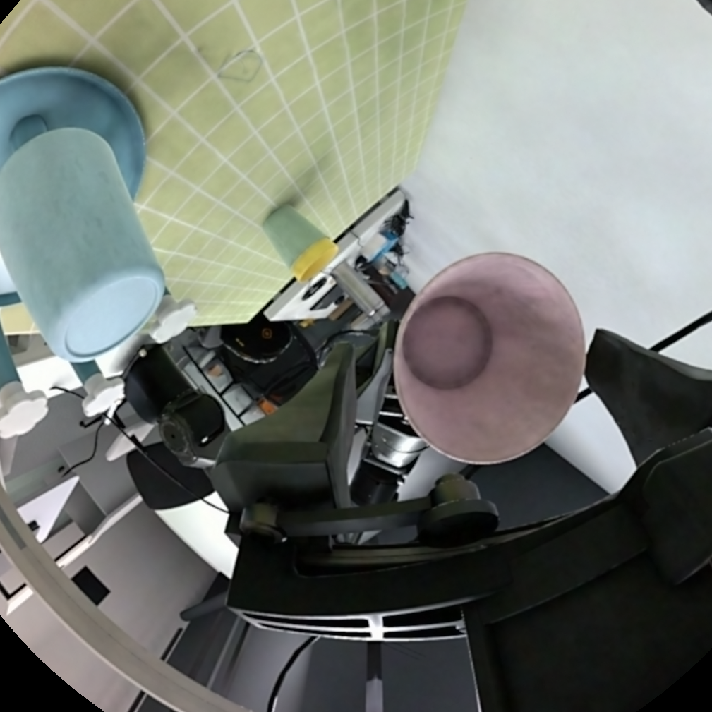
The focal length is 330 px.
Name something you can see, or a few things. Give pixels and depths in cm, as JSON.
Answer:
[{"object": "green cup", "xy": [288, 239], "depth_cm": 42.0}, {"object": "pink cup", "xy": [512, 388], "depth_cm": 14.7}, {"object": "steel flask", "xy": [348, 274], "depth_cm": 111.1}, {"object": "yellow cup", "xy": [303, 268], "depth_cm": 42.5}]

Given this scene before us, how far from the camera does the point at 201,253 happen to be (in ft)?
1.226

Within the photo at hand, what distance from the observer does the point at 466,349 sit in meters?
0.183

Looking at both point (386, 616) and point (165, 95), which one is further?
point (165, 95)

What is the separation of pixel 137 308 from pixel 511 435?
0.533 ft

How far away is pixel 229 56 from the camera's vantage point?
14.7cm

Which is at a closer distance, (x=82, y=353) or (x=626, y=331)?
(x=82, y=353)

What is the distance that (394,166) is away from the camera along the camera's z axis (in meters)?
0.617

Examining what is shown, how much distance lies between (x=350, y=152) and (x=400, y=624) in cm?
52.4

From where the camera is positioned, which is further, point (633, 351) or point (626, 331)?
point (626, 331)

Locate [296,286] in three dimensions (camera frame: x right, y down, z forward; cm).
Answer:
(-19.5, -22.3, 103.5)

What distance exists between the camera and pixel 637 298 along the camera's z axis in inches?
15.59

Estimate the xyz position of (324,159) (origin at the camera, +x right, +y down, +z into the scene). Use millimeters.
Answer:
(-46, -272, 396)

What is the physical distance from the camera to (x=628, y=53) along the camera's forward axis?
125 mm

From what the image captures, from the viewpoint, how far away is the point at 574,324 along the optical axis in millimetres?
105

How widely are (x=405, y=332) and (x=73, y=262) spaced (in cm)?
16.1

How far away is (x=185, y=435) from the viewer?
38.2cm

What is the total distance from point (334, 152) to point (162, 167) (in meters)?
0.268
